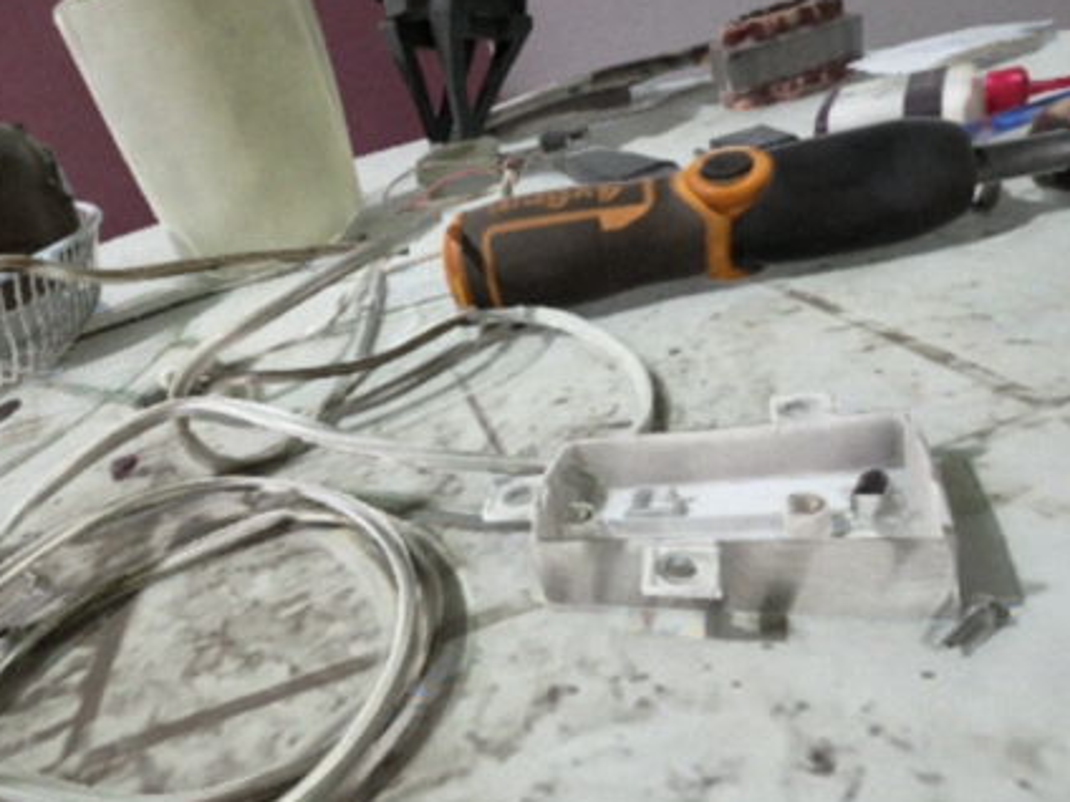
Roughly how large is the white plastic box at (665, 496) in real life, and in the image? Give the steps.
Actual span ≈ 8.7 cm
Edges: (489, 490), (948, 508)
Span in pixels = √((948 - 489)² + (508 - 490)²) = 459 px
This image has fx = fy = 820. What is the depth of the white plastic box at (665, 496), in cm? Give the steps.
Depth = focal length × actual span / span in pixels = 820 × 8.7 / 459 = 15.5 cm
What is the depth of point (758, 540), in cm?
14.3
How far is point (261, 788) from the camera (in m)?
0.14
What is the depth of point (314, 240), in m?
0.50
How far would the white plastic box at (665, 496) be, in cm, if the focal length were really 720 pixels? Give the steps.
Depth = focal length × actual span / span in pixels = 720 × 8.7 / 459 = 13.6 cm
